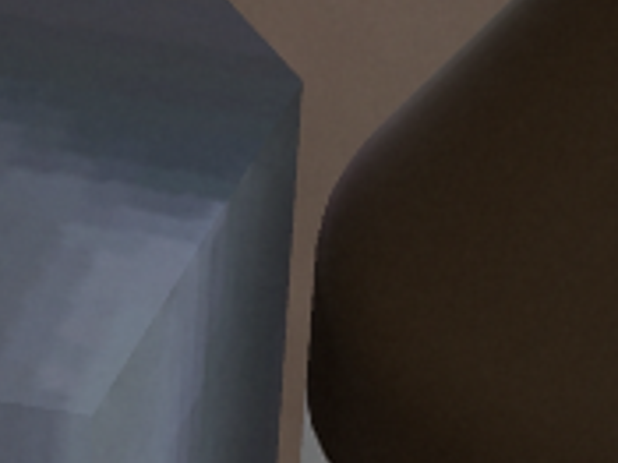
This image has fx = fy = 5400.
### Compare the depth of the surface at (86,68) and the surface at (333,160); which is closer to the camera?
surface at (86,68)

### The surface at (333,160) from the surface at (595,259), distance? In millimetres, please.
190

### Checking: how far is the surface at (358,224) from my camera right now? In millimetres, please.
392

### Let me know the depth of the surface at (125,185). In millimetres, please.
376

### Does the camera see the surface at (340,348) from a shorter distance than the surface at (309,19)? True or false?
True

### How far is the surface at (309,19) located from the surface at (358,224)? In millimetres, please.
166

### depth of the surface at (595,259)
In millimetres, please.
375

